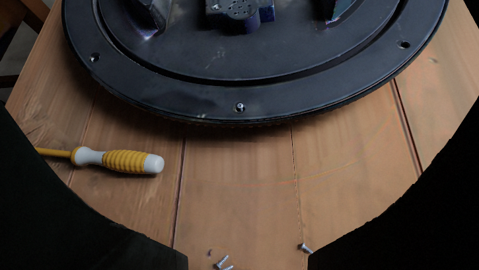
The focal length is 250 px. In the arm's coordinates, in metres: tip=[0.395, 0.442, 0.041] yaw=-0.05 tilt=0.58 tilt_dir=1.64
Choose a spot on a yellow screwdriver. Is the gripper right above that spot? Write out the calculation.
Yellow screwdriver: pixel (128, 162)
Spot straight below the gripper: (259, 248)
Gap right in the picture ≈ -0.100 m
Gap up in the picture ≈ 0.060 m
Picture right, in the arm's axes = (cos(yaw), sin(yaw)) = (cos(-0.05), sin(-0.05)) = (0.999, -0.050)
Picture up, in the arm's axes = (-sin(yaw), cos(yaw)) = (0.050, 0.999)
Move = gap right × picture right + gap up × picture up = -0.100 × (0.999, -0.050) + 0.060 × (0.050, 0.999) = (-0.097, 0.065) m
Target = tip + move = (0.395, 0.442) + (-0.097, 0.065) = (0.298, 0.507) m
Length of the move = √((-0.097)² + 0.065²) = 0.117 m
Lined up (within 0.02 m)? 0.117 ≥ 0.02, so no
